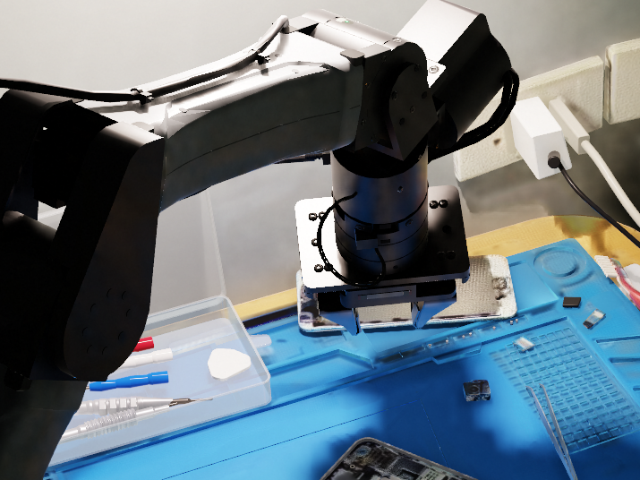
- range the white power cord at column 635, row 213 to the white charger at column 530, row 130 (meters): 0.09
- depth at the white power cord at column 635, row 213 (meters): 1.71
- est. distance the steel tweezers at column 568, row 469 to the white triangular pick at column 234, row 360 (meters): 0.25
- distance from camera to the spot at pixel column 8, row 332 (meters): 1.22
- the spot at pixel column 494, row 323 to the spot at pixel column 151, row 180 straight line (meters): 0.56
